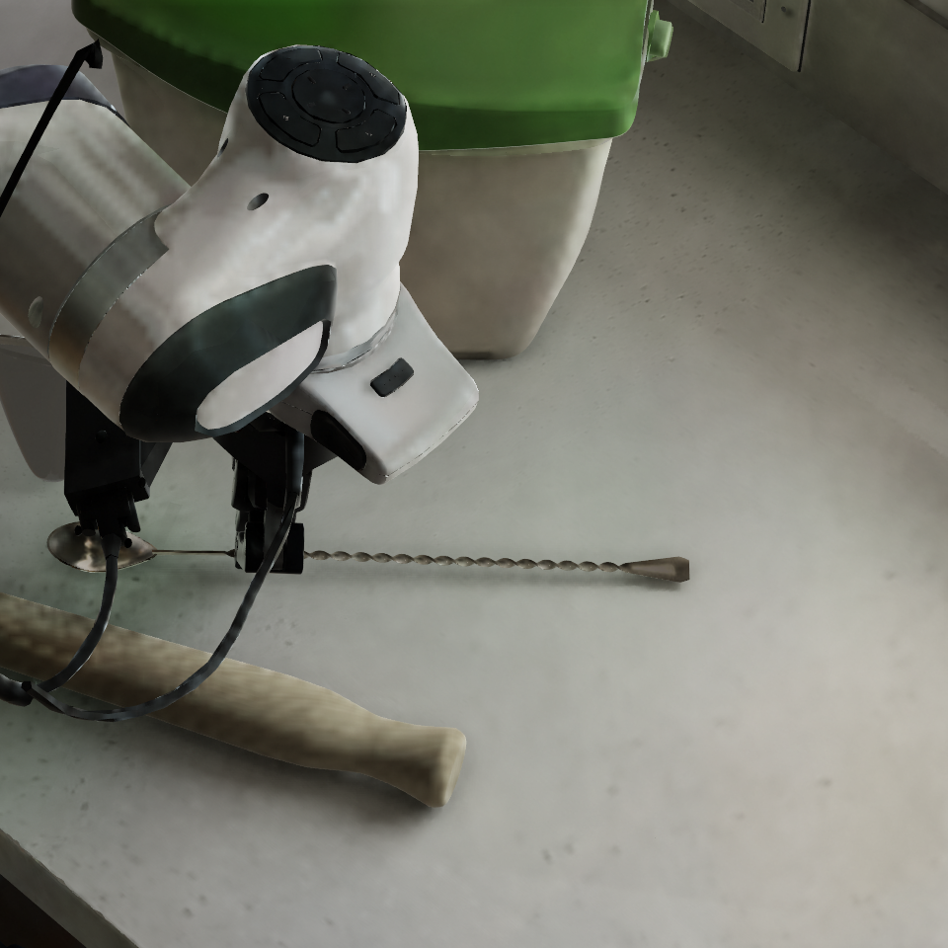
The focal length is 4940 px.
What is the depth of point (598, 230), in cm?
251.9
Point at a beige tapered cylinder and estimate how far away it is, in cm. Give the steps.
Location: (253, 710)
Edge pixels: (296, 764), (320, 686)
Apparent size = √((320 − 296)² + (764 − 686)²) = 82 px
Real size ≈ 3.8 cm
Distance from the camera = focal length × real size / apparent size = 4940 × 3.8 / 82 = 228.9 cm
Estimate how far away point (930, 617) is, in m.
2.370
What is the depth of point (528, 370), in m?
2.458
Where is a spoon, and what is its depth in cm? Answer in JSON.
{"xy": [670, 566], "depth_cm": 237.3}
